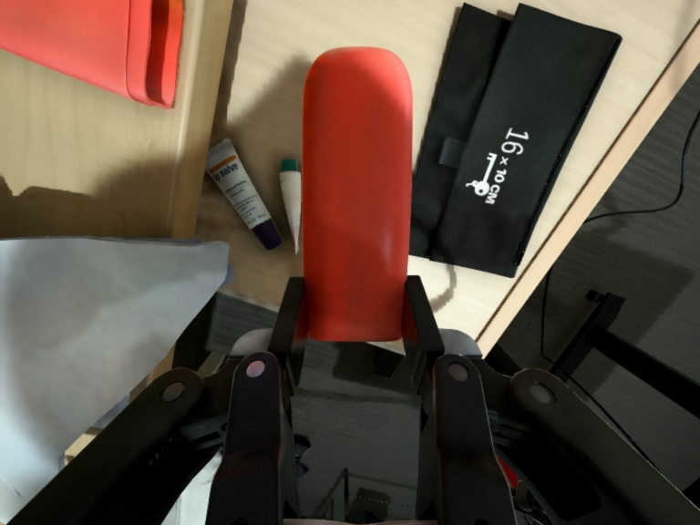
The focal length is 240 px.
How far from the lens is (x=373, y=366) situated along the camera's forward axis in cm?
112.3

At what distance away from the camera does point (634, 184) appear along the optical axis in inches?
34.59

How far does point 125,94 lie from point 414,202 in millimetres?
170

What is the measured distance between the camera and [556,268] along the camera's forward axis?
3.221ft

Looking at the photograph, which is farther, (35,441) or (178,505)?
(178,505)

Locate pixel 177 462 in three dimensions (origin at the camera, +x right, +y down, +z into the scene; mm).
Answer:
(-47, 55, 66)

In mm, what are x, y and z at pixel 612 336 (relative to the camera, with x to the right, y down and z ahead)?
(985, 279, 913)

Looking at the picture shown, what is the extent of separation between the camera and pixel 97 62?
88 millimetres

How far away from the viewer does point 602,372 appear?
1.175 m

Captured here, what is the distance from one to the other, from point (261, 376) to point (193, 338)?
121.2 cm

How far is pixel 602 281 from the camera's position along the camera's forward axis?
1007 millimetres

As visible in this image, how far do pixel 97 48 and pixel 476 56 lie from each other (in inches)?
7.82

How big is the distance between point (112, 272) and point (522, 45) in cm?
25.5

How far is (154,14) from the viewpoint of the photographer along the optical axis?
97 mm

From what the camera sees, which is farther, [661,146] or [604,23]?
[661,146]

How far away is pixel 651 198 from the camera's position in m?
0.897

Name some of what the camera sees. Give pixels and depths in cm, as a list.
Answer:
- black pouch (514, 153): 17.8 cm
- small tube (223, 168): 17.4 cm

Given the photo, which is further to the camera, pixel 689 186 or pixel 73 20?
pixel 689 186
